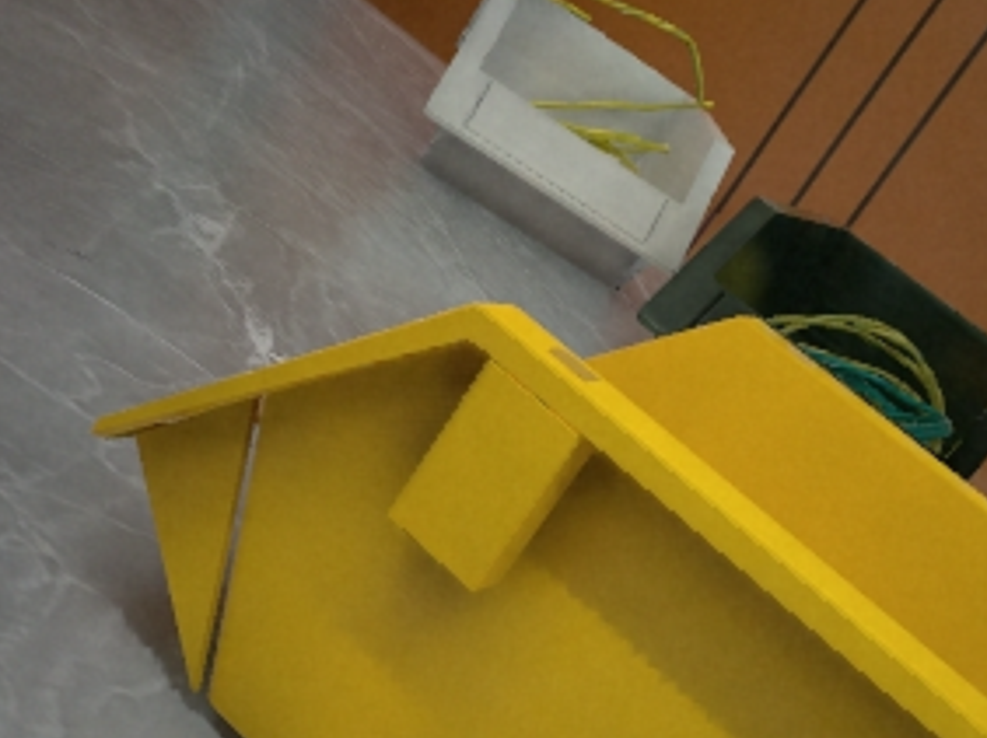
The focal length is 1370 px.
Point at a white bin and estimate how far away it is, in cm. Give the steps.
Pixel: (561, 215)
Edge pixels: (452, 60), (699, 219)
Span in the image = √((699 - 452)² + (219 - 60)²) = 294 px
Real span ≈ 12.1 cm
Distance from the camera = focal length × real span / span in the image = 1370 × 12.1 / 294 = 56.4 cm
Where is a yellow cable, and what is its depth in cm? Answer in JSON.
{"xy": [929, 382], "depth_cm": 54.2}
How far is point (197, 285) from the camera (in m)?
0.34
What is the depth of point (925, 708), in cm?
15.2
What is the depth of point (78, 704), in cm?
19.4
